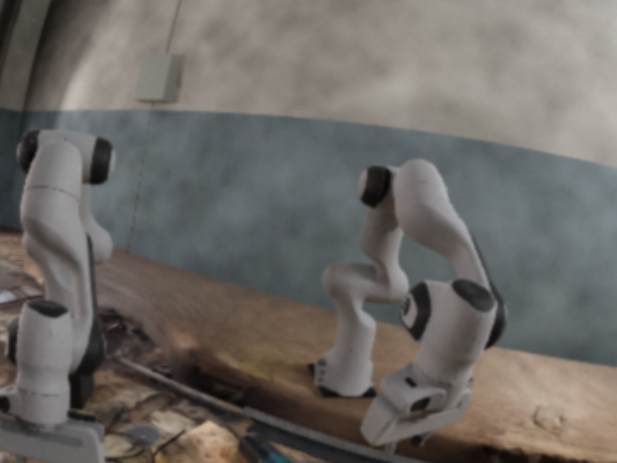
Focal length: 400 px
Q1. At what distance from the camera does the long grey pipe @ x=233, y=410 appear?
1) 1.13 meters
2) 0.33 meters
3) 0.49 meters
4) 0.75 meters
A1. 1

Q2. Give the depth of the spot at x=542, y=122 relative to the camera.
1) 1.66 meters
2) 3.43 meters
A2. 1

Q3. I'm trying to tell which is farther from the camera, the spot at x=580, y=183 or the spot at x=370, y=197.
1) the spot at x=580, y=183
2) the spot at x=370, y=197
A3. 1

